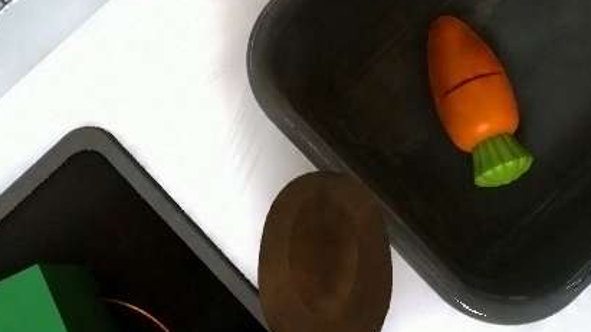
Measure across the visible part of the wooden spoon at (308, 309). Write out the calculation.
Real span ~ 3.4 cm
Edge pixels: (261, 309), (387, 309)
Span in the image = 387 - 261 = 126 px
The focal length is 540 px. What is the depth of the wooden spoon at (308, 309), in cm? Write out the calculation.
Depth = focal length * real span / span in the image = 540 * 3.4 / 126 = 14.6 cm
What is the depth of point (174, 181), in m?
0.232
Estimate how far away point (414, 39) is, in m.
0.294
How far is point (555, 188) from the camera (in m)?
0.286
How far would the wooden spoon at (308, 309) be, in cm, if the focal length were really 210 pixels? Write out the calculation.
Depth = focal length * real span / span in the image = 210 * 3.4 / 126 = 5.7 cm
